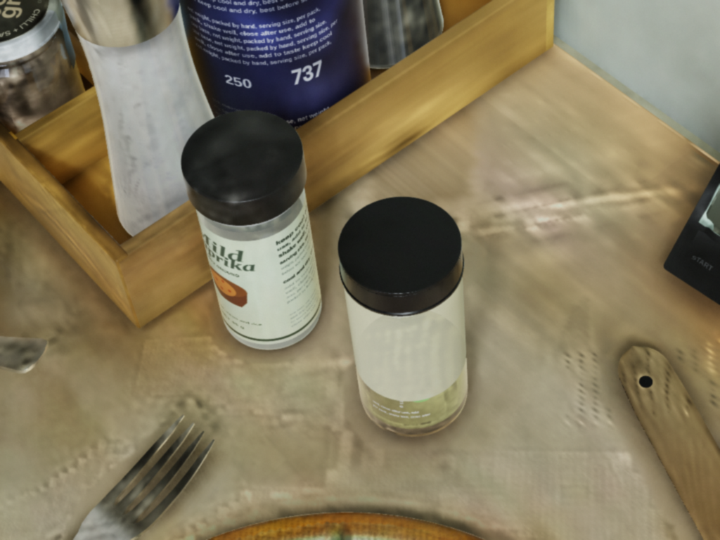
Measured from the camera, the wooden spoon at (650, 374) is 671 millimeters away.
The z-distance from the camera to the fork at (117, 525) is 655 millimeters.
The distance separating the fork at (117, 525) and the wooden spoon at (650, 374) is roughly 236 millimeters.
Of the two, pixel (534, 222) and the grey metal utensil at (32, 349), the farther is pixel (534, 222).
